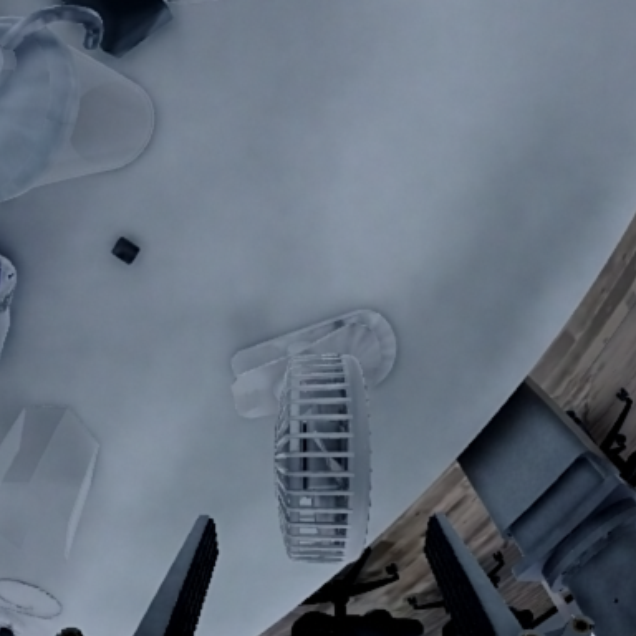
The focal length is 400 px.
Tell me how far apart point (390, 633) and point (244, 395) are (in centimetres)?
160.1

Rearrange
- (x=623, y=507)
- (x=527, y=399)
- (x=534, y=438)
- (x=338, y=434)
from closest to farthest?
1. (x=338, y=434)
2. (x=623, y=507)
3. (x=534, y=438)
4. (x=527, y=399)

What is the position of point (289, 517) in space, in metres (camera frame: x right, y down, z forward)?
(-0.014, 0.099, 0.181)

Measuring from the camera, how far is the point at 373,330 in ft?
1.098

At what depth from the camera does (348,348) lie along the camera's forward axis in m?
0.321

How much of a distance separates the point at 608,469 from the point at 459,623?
398 mm

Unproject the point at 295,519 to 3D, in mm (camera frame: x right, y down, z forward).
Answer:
(-11, 98, 177)

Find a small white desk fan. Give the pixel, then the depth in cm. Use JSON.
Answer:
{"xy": [332, 444], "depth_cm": 22.3}

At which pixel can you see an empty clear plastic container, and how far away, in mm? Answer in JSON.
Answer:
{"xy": [24, 482], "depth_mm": 226}

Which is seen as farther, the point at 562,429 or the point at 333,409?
the point at 562,429

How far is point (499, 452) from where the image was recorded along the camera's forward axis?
0.424 m

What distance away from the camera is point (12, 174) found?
0.105 meters

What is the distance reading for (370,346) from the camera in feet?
1.085

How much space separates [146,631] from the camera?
8.2 cm

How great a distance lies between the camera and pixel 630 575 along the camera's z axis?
0.758 feet

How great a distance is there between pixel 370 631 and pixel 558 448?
1473mm

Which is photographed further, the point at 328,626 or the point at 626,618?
the point at 328,626

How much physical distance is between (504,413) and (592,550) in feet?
0.669

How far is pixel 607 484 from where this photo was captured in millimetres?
284
